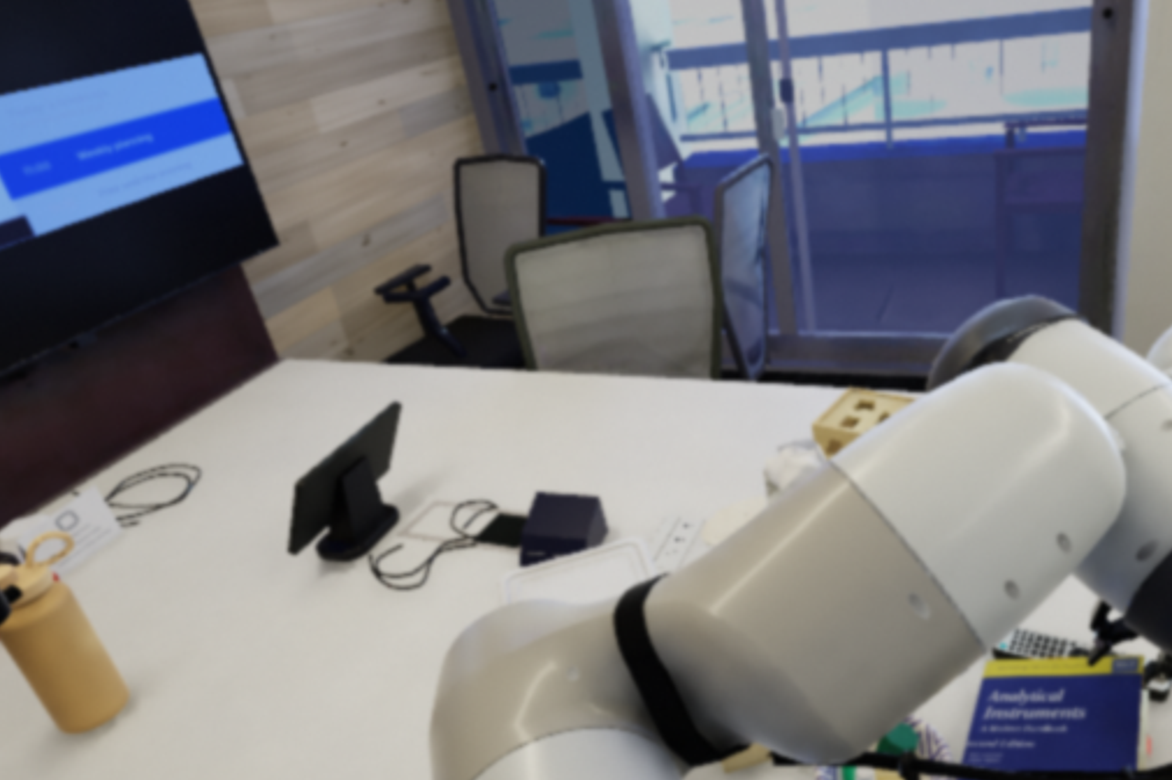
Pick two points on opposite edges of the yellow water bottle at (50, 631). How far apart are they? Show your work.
Actual size ~ 25.2 cm
Opposite edges: (25, 563), (88, 731)
Apparent size = sqrt((88 - 25)**2 + (731 - 563)**2) = 179 px
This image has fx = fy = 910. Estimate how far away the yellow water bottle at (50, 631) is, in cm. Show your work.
Distance from the camera = focal length * actual size / apparent size = 910 * 25.2 / 179 = 128.1 cm
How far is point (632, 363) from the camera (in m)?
2.230
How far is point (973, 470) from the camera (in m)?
0.371
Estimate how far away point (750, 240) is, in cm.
250.3
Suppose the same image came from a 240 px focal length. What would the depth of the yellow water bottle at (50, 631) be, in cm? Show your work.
Distance from the camera = focal length * actual size / apparent size = 240 * 25.2 / 179 = 33.8 cm
